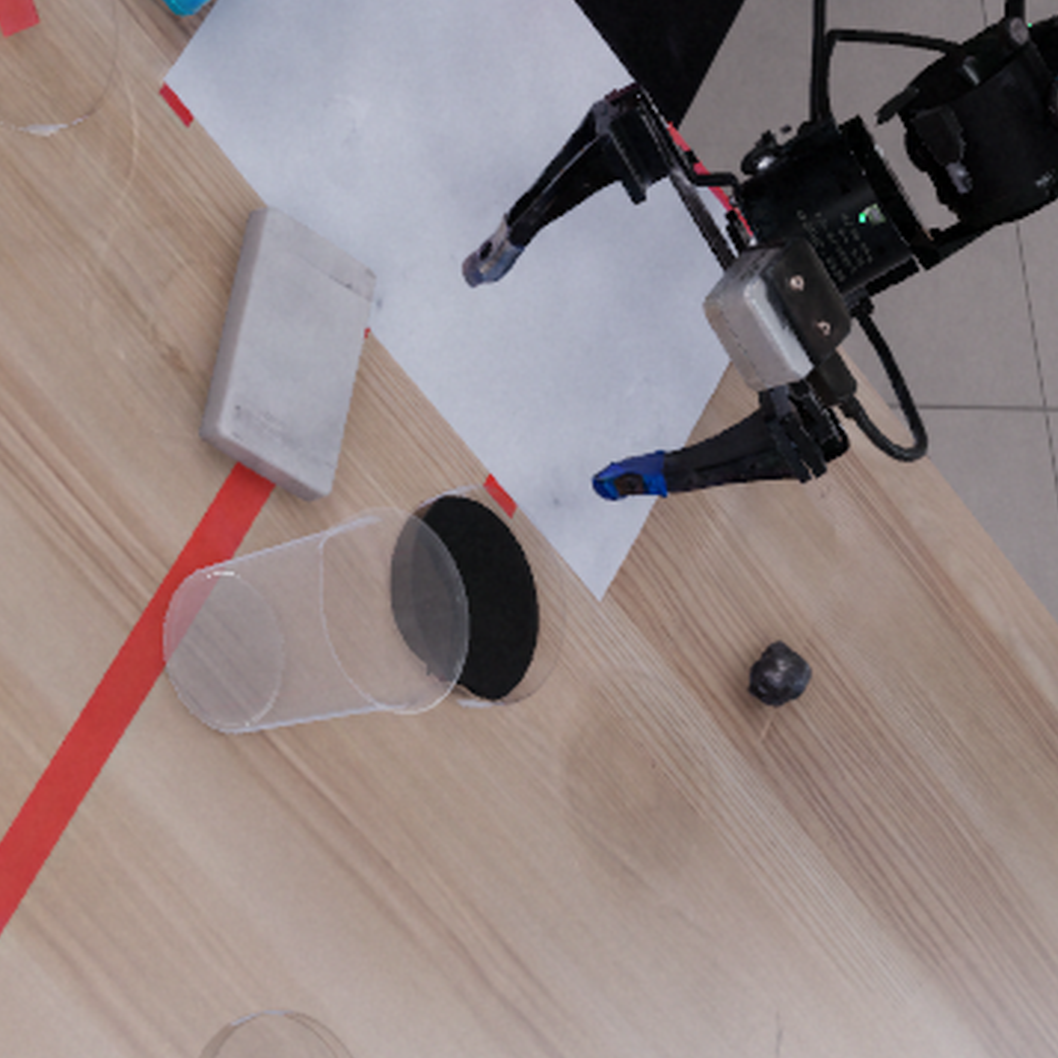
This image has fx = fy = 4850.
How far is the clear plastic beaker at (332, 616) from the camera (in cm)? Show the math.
Physical size ≈ 11.5 cm
Edge pixels: (163, 635), (468, 602)
Apparent size = √((468 − 163)² + (635 − 602)²) = 307 px
Distance from the camera = focal length × physical size / apparent size = 4850 × 11.5 / 307 = 181.7 cm
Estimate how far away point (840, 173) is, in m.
1.824
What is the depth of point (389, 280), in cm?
195.6
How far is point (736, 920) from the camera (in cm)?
202.3
